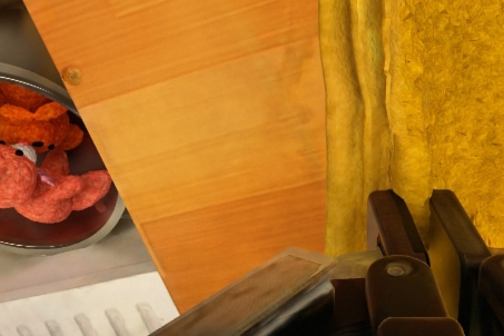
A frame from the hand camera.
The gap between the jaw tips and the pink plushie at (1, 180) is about 264 millimeters.
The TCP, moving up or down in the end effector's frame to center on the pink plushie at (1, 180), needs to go 62 millimeters down.
